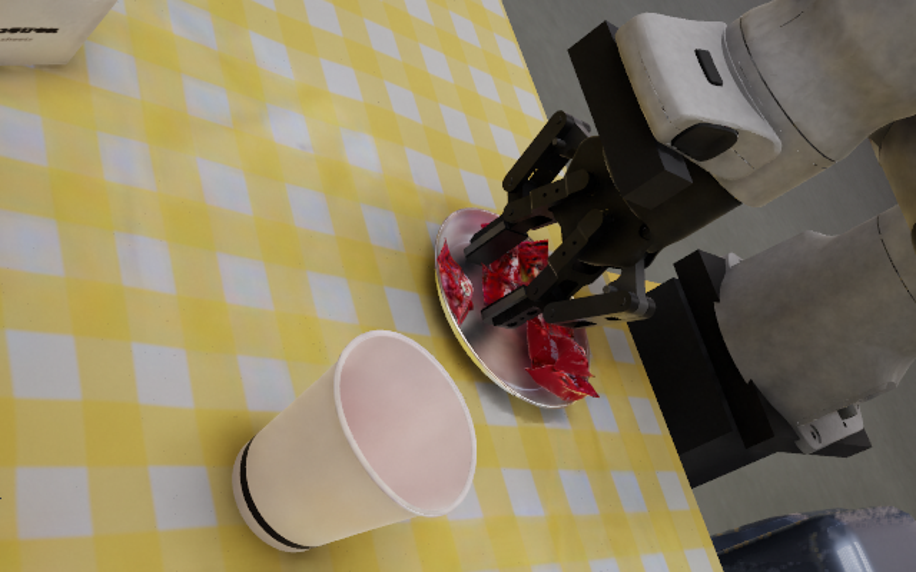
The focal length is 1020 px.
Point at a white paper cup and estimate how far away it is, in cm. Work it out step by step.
Position in the image: (392, 402)
Edge pixels: (276, 548), (450, 377)
Apparent size = sqrt((450 - 276)^2 + (548 - 377)^2) = 244 px
Physical size ≈ 10.2 cm
Depth = focal length * physical size / apparent size = 1020 * 10.2 / 244 = 42.6 cm
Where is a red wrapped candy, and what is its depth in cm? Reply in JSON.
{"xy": [570, 355], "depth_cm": 62.6}
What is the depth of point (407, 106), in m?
0.680
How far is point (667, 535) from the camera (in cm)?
65.8
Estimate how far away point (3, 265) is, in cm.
40.0
